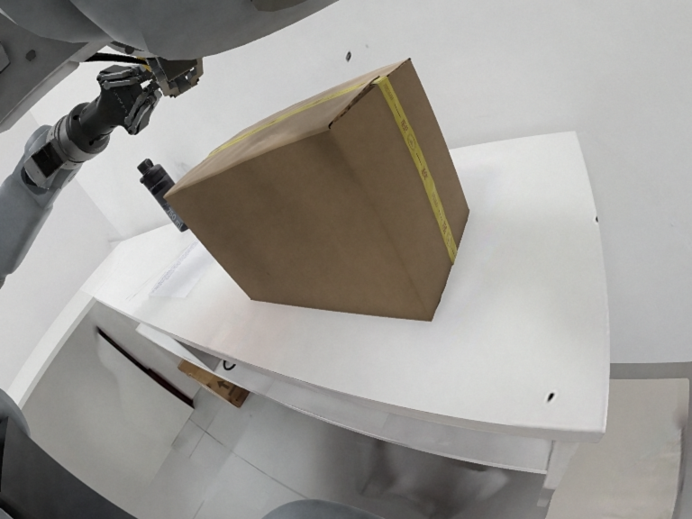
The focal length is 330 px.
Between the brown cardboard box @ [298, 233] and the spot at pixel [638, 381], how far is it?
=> about 946 millimeters
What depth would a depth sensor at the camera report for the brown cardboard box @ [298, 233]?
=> about 263 millimeters
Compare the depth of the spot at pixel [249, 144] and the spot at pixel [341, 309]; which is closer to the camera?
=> the spot at pixel [249, 144]
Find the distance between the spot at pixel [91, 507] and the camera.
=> about 199 millimeters
